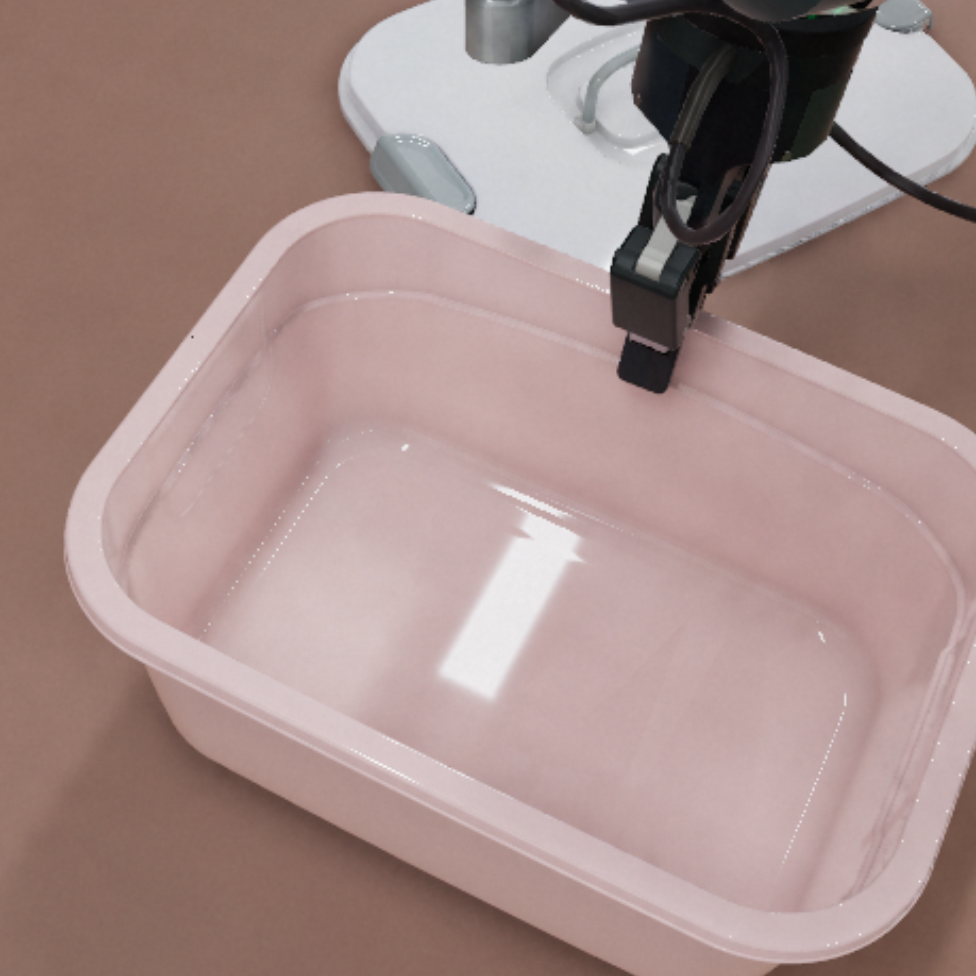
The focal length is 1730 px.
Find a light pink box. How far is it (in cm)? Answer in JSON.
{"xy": [458, 530], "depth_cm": 80.3}
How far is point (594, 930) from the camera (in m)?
0.653
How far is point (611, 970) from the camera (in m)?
0.703
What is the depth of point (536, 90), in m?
0.958
